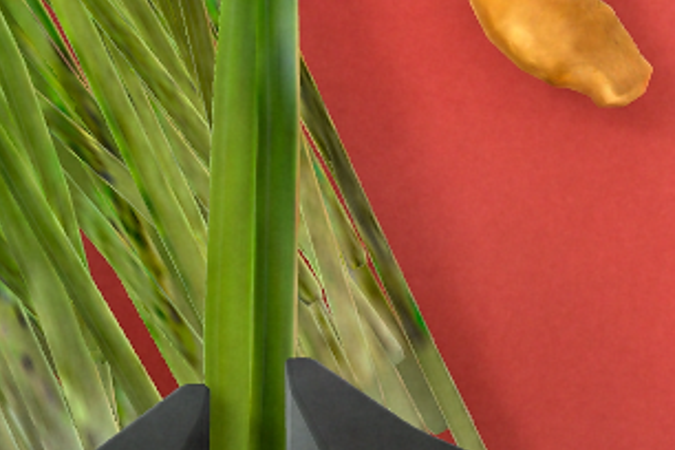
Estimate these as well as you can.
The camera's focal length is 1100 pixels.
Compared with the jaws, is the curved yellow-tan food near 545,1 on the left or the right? right
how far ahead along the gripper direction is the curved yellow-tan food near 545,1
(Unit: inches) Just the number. 3.6
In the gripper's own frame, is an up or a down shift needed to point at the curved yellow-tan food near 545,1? up
